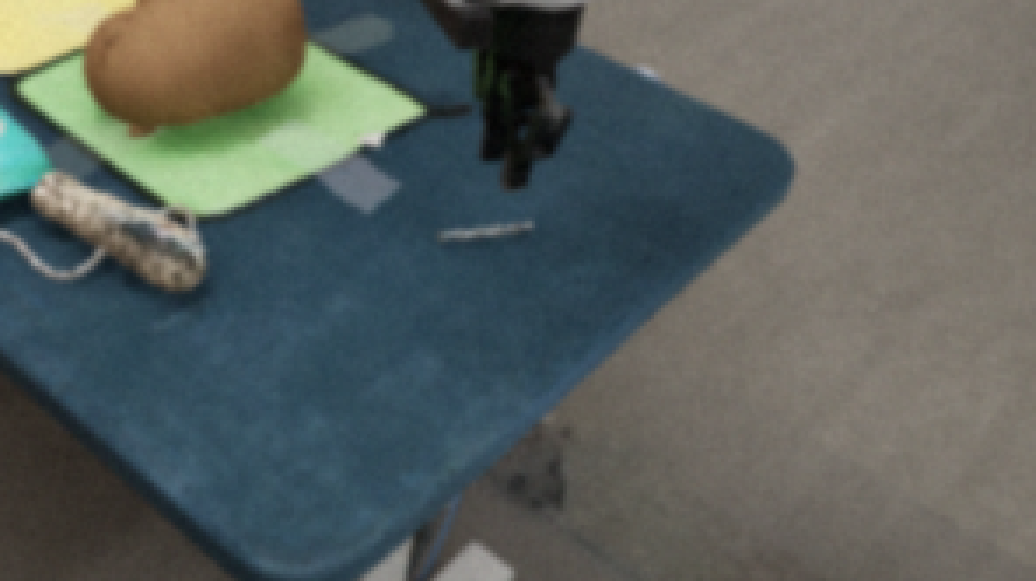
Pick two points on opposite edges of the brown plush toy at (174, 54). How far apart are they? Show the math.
Physical span ≈ 20.7 cm
Edges: (87, 93), (300, 0)
Span in the image = √((300 - 87)² + (93 - 0)²) = 232 px
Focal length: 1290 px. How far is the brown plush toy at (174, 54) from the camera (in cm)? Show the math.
Depth = focal length × physical span / span in the image = 1290 × 20.7 / 232 = 115.1 cm
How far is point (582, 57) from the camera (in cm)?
134.6
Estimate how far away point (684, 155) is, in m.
1.208
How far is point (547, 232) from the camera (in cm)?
109.2
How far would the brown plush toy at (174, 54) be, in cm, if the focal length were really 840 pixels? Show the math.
Depth = focal length × physical span / span in the image = 840 × 20.7 / 232 = 74.9 cm
